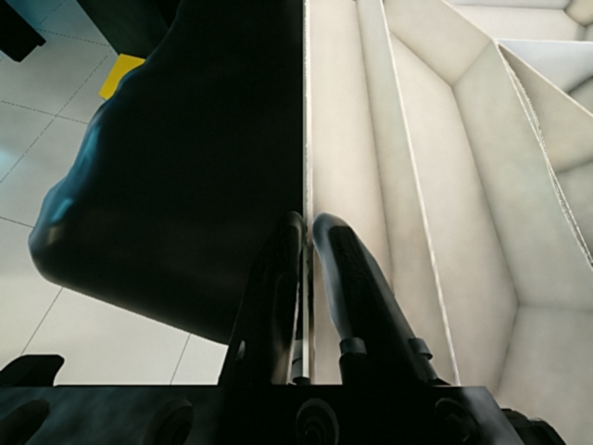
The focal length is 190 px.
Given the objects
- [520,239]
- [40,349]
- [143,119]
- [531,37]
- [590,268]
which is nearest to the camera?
[590,268]

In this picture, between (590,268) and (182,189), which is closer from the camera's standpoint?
(590,268)

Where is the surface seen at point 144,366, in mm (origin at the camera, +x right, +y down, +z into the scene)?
(-584, 553, 729)

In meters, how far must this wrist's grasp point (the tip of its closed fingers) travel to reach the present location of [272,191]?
0.044

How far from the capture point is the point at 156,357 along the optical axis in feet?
2.422

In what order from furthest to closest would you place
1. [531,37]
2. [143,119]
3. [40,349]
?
[40,349] → [531,37] → [143,119]

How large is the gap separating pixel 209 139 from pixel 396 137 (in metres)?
0.135

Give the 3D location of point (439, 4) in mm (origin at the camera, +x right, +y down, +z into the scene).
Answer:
(111, -169, 147)

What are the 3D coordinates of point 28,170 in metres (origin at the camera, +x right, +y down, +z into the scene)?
(-1.360, -0.265, 0.963)

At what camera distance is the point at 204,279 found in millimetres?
120

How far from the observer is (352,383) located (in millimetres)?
34

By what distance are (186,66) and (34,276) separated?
1.264 meters

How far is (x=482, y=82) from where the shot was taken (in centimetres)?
14.1

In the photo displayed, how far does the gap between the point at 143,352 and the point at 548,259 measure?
3.574 ft

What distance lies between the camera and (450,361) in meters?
0.075

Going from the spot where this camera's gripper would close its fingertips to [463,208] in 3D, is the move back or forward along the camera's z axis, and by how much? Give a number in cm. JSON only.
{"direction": "forward", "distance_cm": 2.5}

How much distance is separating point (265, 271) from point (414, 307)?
0.278ft

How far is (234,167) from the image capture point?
0.144 meters

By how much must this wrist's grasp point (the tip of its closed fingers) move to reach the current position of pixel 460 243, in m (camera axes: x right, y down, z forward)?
(0.101, 0.016, 0.017)

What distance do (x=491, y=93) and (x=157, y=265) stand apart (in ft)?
0.844

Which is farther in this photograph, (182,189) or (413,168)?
(182,189)

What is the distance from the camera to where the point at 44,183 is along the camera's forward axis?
3.098ft

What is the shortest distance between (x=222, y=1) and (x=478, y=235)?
0.325 meters

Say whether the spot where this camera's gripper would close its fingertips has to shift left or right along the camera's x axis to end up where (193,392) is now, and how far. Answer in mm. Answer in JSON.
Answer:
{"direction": "left", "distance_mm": 22}

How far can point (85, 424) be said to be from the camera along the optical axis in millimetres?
26

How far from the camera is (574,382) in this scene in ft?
0.263

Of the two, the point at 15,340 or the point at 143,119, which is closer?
the point at 143,119
